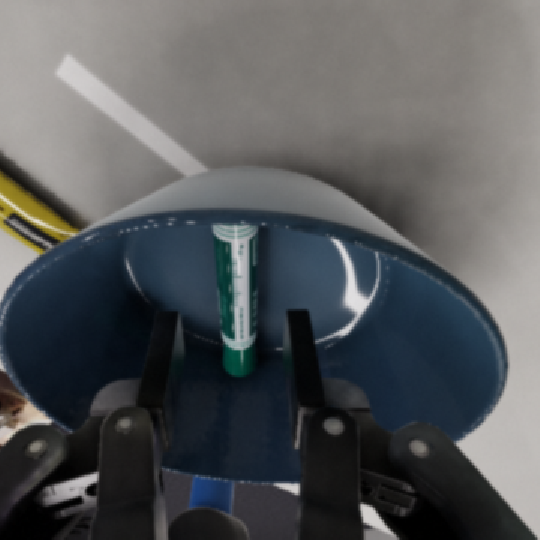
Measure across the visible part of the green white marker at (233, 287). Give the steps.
Actual size ≈ 1.7 cm
Edges: (217, 287), (257, 287)
Size in pixels = 257 − 217 = 40 px
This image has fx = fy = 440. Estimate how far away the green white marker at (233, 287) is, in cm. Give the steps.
Depth = focal length × actual size ÷ size in pixels = 440 × 1.7 ÷ 40 = 18.7 cm
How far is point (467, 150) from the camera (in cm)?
15.6
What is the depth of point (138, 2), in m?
0.13
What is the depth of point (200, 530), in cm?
27.0
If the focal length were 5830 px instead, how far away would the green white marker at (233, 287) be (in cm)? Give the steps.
Depth = focal length × actual size ÷ size in pixels = 5830 × 1.7 ÷ 40 = 247.8 cm
